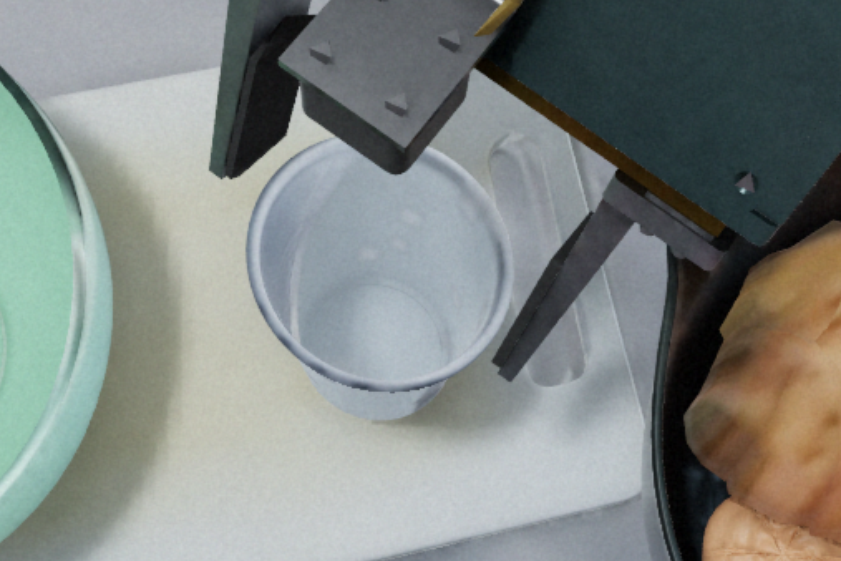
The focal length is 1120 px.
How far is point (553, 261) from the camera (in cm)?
25.4
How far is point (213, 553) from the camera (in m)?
0.372
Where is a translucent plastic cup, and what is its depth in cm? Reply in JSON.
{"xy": [425, 239], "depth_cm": 35.0}
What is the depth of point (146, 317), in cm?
38.3
